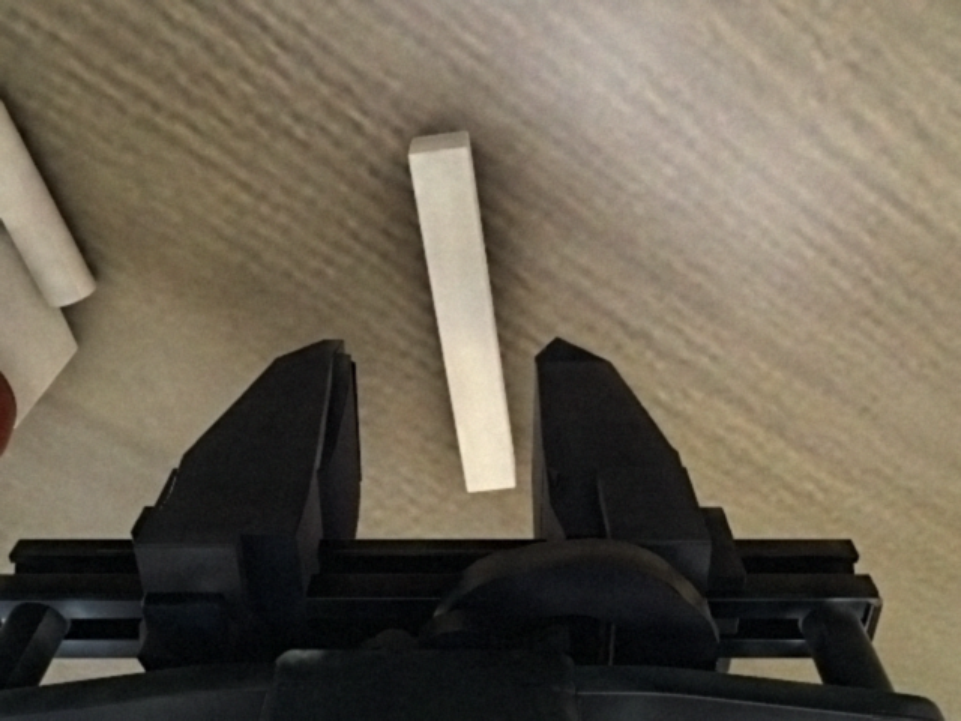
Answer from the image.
the small wooden rod @ 27,226 vertical misalignment, end effector frame: 2.0 centimeters up
Hand cam up/down from the tool axis for the spot at pixel 930,165: Up
the spot at pixel 930,165 observed depth: 16.2 centimeters
jaw tips to the small wooden rod @ 27,226 forward along the approach axis: 2.5 centimeters
